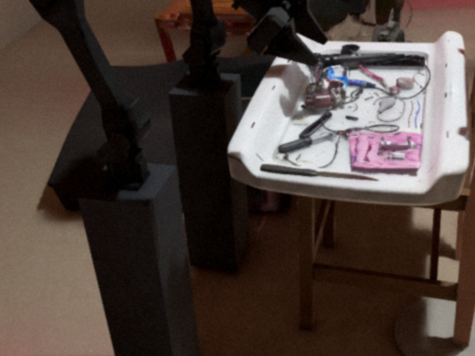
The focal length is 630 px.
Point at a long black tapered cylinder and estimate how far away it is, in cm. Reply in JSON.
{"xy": [374, 57], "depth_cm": 152.6}
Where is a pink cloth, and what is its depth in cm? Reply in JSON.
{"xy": [363, 147], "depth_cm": 117.9}
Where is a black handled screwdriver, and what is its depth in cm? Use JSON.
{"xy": [300, 144], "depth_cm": 121.7}
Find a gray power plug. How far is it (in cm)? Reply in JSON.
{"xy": [385, 101], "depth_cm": 134.4}
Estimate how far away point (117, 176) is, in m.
1.140
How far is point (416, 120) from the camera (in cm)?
129.2
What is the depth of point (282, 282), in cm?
171.9
